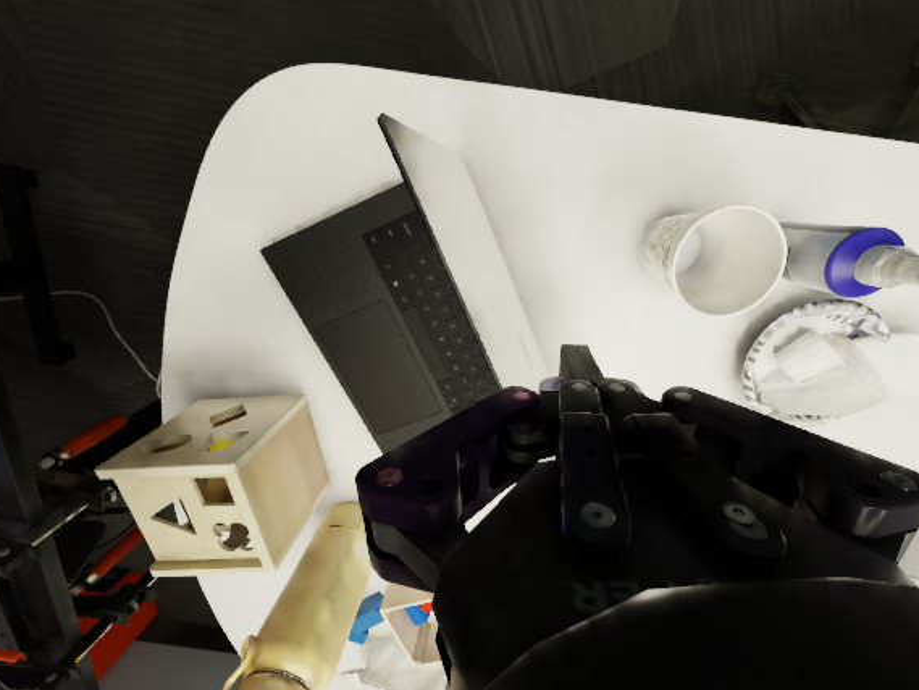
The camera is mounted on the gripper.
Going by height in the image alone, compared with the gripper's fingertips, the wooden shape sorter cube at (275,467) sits lower.
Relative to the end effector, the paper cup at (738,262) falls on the right.
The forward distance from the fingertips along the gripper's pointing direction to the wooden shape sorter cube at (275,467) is 17.8 cm.
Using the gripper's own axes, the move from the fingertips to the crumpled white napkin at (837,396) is 34.6 cm to the right, 14.5 cm down and 23.8 cm forward.
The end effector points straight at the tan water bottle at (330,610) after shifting 21.2 cm to the left and 34.4 cm down.
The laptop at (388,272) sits 30.3 cm from the gripper's fingertips.
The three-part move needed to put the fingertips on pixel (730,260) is 18.0 cm to the right, 0.8 cm up and 21.7 cm forward.
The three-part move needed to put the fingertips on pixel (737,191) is 20.4 cm to the right, 6.6 cm up and 27.7 cm forward.
